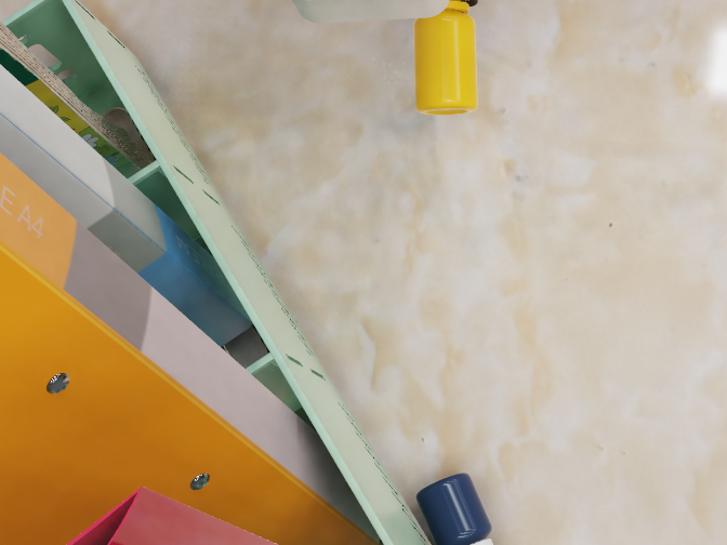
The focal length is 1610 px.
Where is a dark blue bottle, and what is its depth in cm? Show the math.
Location: (463, 512)
Edges: (439, 480), (468, 544)
Size in the image = √((468 − 439)² + (544 − 480)²) = 70 px
Physical size ≈ 2.4 cm
Distance from the camera = focal length × physical size ÷ size in the image = 1610 × 2.4 ÷ 70 = 55.2 cm
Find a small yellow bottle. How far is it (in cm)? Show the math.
Location: (448, 93)
Edges: (414, 63), (475, 61)
Size in the image = √((475 − 414)² + (63 − 61)²) = 61 px
Physical size ≈ 2.1 cm
Distance from the camera = focal length × physical size ÷ size in the image = 1610 × 2.1 ÷ 61 = 55.4 cm
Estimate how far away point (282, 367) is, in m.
0.532
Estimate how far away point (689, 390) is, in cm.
58.5
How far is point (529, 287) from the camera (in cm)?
61.0
